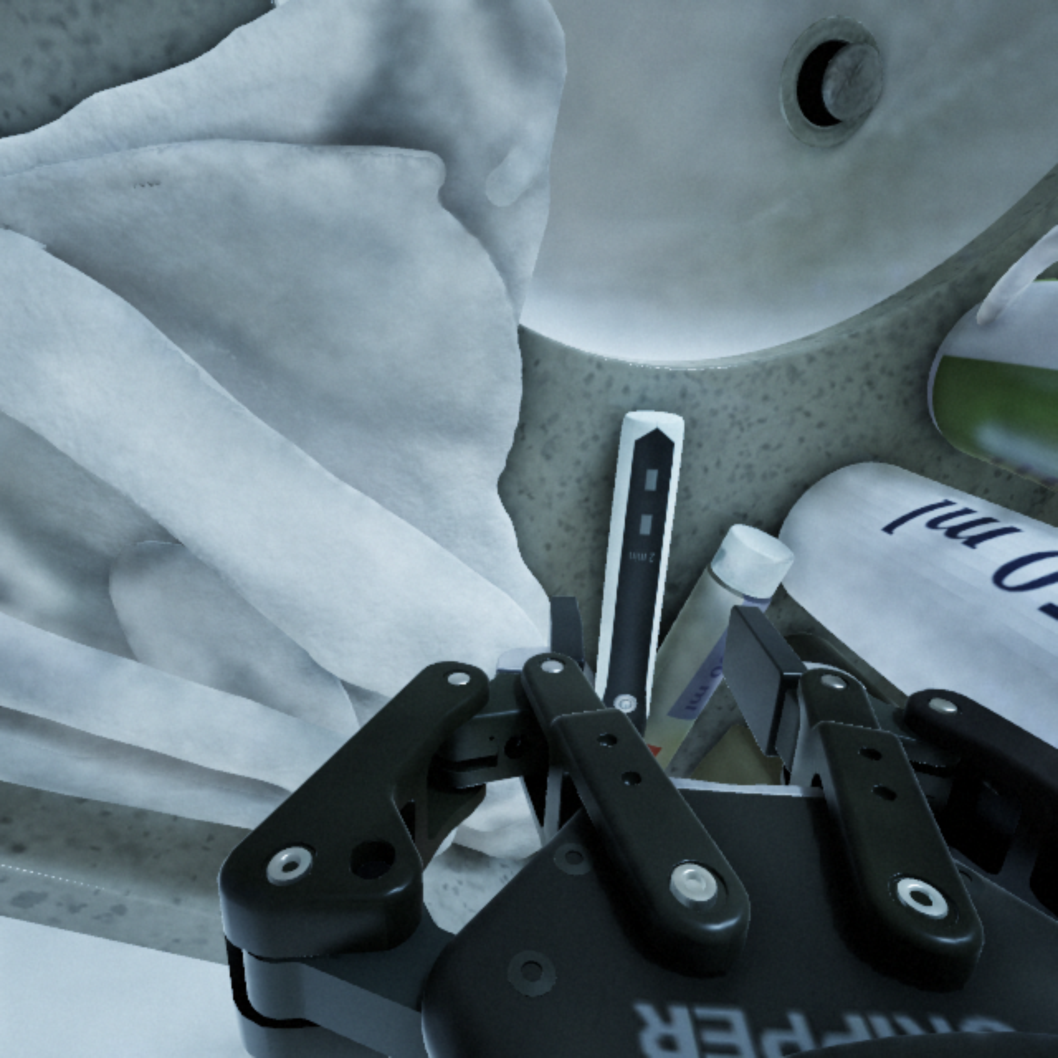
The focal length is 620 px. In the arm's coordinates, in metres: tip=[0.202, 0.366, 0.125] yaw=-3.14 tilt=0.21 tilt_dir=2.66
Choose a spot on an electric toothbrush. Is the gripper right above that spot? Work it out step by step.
Electric toothbrush: at (650, 511)
Where the gripper would land: (569, 505)
Gap right in the image ≈ 0.026 m
Gap up in the image ≈ 0.007 m
Image right, in the arm's axes = (cos(yaw), sin(yaw)) = (cos(-3.14), sin(-3.14)) = (-1.000, -0.002)
Image up, in the arm's axes = (-sin(yaw), cos(yaw)) = (0.002, -1.000)
Move = gap right · image right + gap up · image up = 0.026 · (-1.000, -0.002) + 0.007 · (0.002, -1.000) = (-0.026, -0.007) m
Goal = tip + move = (0.202, 0.366) + (-0.026, -0.007) = (0.176, 0.359) m
Length of the move = √((-0.026)² + (-0.007)²) = 0.027 m
Lined up (within 0.02 m)? 0.027 ≥ 0.02, so no
